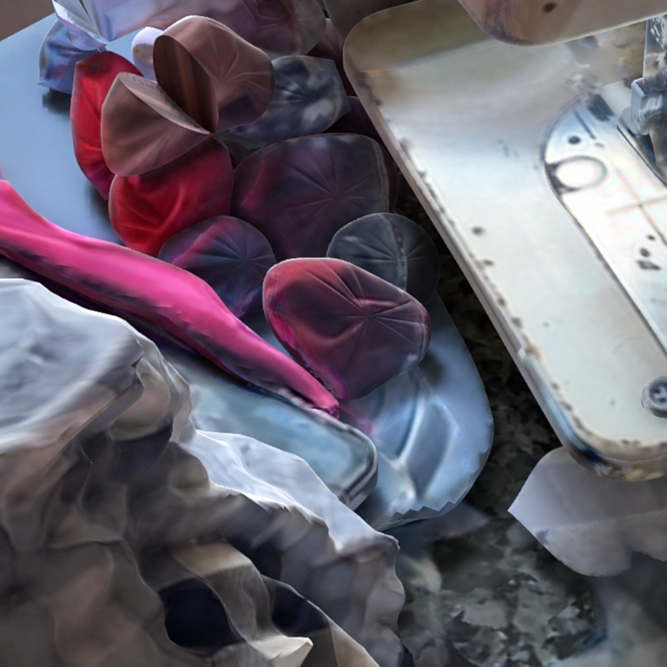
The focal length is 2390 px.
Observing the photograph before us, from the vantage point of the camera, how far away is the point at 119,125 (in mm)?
637

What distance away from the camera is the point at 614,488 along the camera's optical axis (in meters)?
0.609

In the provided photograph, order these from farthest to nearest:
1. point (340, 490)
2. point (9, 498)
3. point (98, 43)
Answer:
point (98, 43)
point (340, 490)
point (9, 498)

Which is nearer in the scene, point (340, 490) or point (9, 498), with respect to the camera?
point (9, 498)

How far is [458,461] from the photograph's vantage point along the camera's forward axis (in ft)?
1.996

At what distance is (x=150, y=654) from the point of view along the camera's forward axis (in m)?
0.469

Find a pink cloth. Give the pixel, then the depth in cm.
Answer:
(211, 323), 61.4 cm

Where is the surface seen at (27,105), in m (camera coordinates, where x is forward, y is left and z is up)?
(0.725, 0.093, 0.069)

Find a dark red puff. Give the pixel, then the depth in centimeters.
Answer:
(346, 301), 61.1 centimeters

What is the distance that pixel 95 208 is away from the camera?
68.5 cm

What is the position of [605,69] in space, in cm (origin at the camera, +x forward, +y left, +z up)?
(64.5, -7.3, 7.1)

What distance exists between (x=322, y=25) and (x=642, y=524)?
0.177 m

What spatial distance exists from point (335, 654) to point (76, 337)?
0.331 ft

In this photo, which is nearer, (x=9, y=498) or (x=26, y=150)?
(x=9, y=498)

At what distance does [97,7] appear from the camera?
67.4 centimetres

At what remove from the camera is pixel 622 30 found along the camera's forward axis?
25.80 inches

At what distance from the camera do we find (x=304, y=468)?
572mm

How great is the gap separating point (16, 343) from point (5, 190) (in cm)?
20.7

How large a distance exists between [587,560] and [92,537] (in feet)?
0.556
